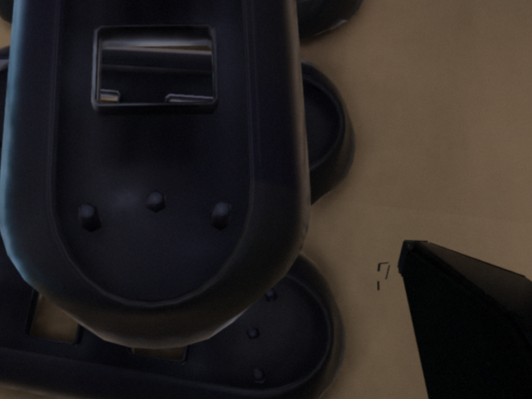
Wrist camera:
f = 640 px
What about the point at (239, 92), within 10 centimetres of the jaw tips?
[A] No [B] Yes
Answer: [B] Yes
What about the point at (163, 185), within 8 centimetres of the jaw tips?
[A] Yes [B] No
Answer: [A] Yes
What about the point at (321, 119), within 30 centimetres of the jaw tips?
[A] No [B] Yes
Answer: [B] Yes
